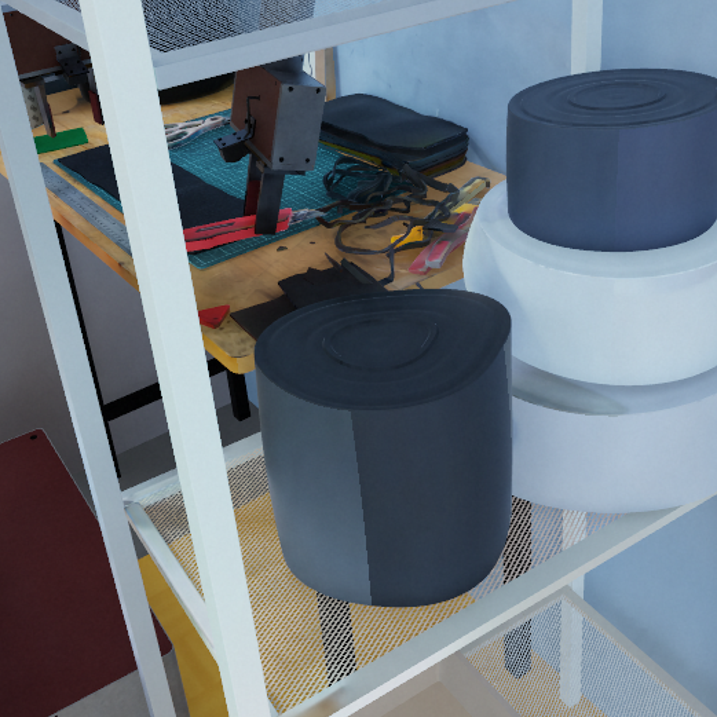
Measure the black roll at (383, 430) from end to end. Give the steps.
True size ≈ 25.2 cm
Endpoints: (381, 292), (386, 606)
Size in pixels = √((386 - 381)² + (606 - 292)²) = 314 px
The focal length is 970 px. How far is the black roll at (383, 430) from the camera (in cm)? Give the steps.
Depth = focal length × true size / size in pixels = 970 × 25.2 / 314 = 77.8 cm
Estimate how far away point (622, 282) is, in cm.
76.0
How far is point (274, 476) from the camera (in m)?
0.757
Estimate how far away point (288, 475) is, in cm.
73.7
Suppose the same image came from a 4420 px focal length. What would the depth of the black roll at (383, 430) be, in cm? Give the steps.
Depth = focal length × true size / size in pixels = 4420 × 25.2 / 314 = 354.7 cm
